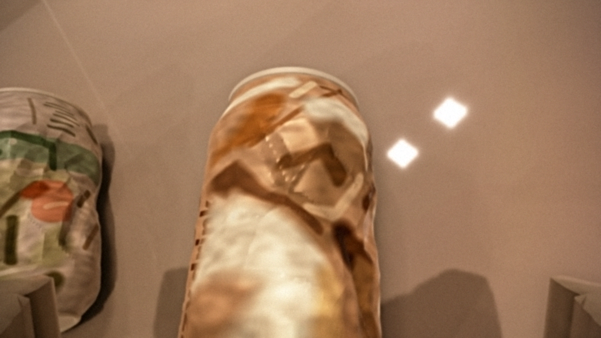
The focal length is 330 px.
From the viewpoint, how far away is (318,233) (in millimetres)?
95

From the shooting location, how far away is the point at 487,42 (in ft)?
0.544

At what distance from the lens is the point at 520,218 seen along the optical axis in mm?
129

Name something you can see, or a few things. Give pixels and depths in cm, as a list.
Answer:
- crushed brown can (277, 215): 9.5 cm

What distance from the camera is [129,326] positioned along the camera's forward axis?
153 millimetres

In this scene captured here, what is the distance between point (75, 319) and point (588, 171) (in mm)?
220

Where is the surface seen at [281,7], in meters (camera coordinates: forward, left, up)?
(0.217, 0.012, 0.105)

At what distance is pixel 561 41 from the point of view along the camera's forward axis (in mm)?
156

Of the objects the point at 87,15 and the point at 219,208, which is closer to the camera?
the point at 219,208

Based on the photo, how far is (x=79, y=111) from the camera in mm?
185

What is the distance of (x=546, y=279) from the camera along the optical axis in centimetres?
11.9

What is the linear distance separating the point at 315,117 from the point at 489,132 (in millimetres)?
89

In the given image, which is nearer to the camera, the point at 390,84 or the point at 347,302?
the point at 347,302

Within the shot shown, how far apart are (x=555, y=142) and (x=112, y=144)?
23.0 cm

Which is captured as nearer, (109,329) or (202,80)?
(109,329)

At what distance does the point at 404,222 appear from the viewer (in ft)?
0.459

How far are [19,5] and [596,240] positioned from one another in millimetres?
459

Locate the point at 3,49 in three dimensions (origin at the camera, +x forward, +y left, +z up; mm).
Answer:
(291, 258, 104)
